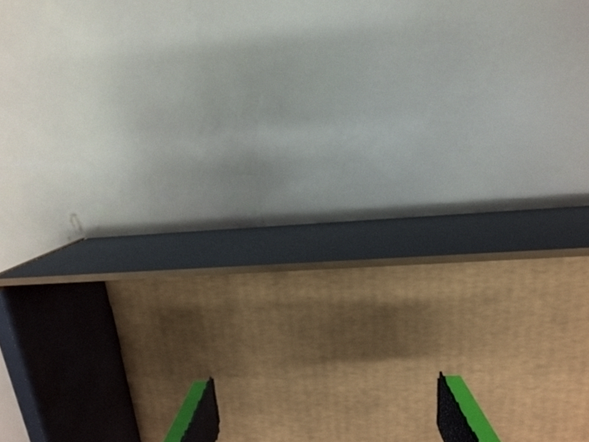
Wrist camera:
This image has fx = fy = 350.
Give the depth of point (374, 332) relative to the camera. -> The range from the camera to point (374, 332) is 169 millimeters.
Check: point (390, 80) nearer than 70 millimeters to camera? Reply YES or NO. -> NO
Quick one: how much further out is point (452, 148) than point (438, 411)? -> Point (452, 148) is more remote from the camera than point (438, 411) by 20 millimeters.
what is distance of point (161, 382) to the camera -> Point (161, 382) has a depth from the camera of 183 millimeters.
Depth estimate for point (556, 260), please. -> The distance between the lens and point (556, 260) is 156 millimeters.
